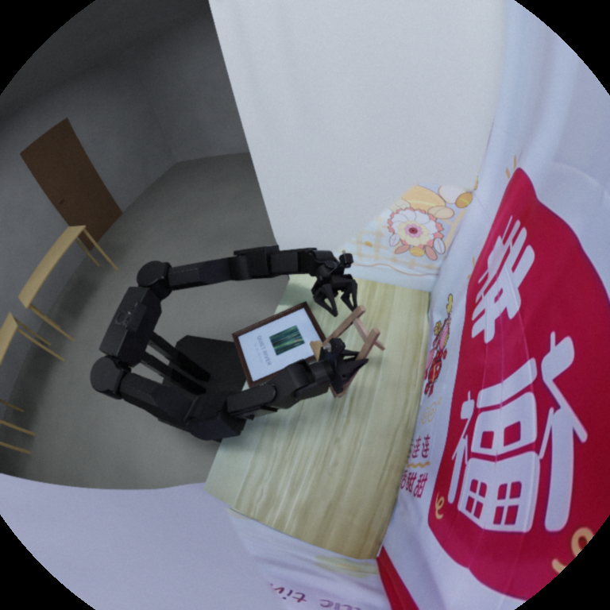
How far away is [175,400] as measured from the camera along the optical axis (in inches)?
25.40

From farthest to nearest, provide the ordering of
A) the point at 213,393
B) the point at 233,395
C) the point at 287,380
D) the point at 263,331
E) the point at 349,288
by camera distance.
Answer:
1. the point at 213,393
2. the point at 263,331
3. the point at 349,288
4. the point at 233,395
5. the point at 287,380

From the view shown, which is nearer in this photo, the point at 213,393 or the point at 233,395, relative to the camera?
the point at 233,395

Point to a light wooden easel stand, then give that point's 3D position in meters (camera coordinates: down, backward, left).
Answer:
(367, 347), at (0.096, -0.561, -0.141)

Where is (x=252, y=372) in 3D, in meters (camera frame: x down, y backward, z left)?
(0.235, -0.858, 0.185)

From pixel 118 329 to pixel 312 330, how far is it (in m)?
0.681

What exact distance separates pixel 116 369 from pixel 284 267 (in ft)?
2.048

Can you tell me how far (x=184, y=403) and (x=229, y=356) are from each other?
81.0cm

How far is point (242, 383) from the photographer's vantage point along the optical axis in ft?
4.469

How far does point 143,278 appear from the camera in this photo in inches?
31.26

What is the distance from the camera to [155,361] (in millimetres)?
955

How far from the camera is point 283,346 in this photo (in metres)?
0.898

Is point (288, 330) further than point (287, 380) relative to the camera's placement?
Yes

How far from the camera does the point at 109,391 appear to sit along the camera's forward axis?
58.8cm

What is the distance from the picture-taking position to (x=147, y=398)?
1.965ft

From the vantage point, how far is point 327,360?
21.88 inches

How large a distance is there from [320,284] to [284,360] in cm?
34.2

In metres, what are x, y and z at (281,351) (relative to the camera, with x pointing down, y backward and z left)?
(0.164, -0.888, 0.083)
